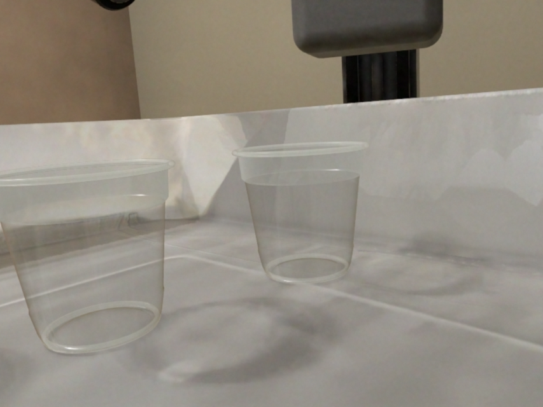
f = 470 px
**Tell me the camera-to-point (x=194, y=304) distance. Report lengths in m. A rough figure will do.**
0.14

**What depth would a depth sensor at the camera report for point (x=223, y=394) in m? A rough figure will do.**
0.09

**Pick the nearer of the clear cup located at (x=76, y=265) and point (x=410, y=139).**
clear cup located at (x=76, y=265)

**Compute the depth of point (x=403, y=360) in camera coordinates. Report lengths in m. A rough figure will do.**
0.10

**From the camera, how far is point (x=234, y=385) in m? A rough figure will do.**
0.10

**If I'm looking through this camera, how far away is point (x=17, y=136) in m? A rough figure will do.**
0.24

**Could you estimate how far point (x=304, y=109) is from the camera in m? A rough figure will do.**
0.22

